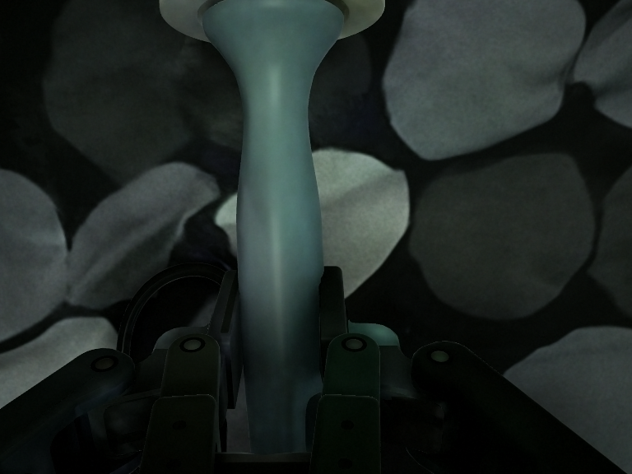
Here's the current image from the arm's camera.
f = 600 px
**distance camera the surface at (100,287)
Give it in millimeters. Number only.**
268

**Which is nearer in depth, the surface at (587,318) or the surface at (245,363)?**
surface at (245,363)

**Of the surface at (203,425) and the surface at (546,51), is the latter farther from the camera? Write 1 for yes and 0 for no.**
1

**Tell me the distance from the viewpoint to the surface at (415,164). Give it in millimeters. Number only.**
255

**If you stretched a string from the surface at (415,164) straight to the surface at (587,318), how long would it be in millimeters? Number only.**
102

